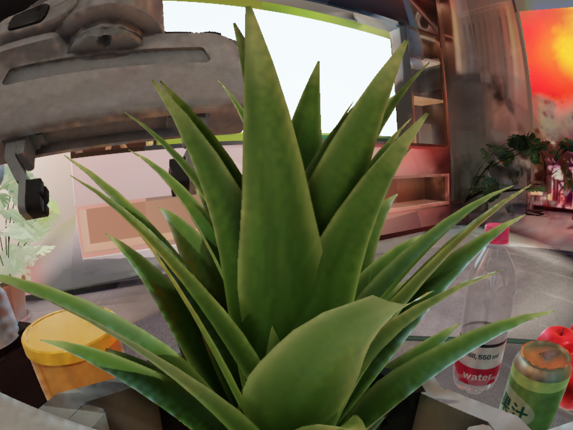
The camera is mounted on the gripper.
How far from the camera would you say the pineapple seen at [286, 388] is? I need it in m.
0.040 m.
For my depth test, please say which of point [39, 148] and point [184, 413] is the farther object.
Point [39, 148].
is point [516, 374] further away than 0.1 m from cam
Yes.
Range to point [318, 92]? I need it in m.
0.055 m.
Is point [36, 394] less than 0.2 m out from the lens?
No.
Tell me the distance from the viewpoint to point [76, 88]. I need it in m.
0.165 m.
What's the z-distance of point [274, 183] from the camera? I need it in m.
0.037 m.
